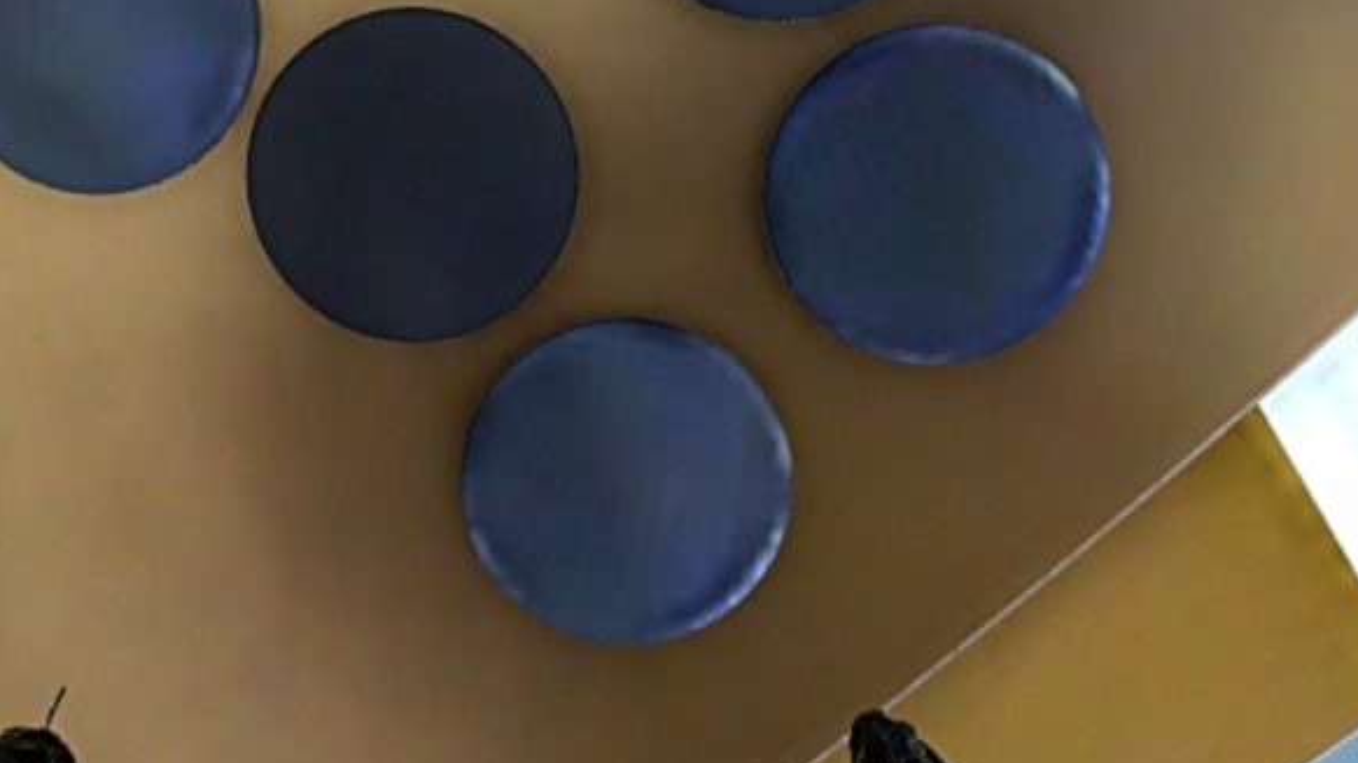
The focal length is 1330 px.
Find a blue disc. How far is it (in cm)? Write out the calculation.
Location: (600, 535)
Opposite edges: (509, 364), (741, 596)
Size in pixels = √((741 − 509)² + (596 − 364)²) = 328 px
Real size ≈ 4.0 cm
Distance from the camera = focal length × real size ÷ size in pixels = 1330 × 4.0 ÷ 328 = 16.2 cm
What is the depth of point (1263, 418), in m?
0.172
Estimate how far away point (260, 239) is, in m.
0.162
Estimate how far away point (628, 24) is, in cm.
15.9
